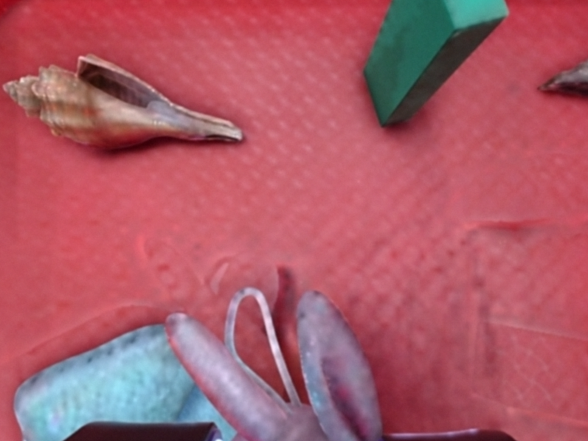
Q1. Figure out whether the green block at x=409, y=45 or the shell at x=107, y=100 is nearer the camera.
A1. The green block.

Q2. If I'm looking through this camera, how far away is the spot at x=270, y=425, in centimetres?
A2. 6.4 centimetres.

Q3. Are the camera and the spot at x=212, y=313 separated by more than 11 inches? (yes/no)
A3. No.

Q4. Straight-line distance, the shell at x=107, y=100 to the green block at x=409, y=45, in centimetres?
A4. 11.1 centimetres.

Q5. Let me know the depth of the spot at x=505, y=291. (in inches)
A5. 4.9 inches.

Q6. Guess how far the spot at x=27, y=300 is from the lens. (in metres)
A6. 0.124 metres.

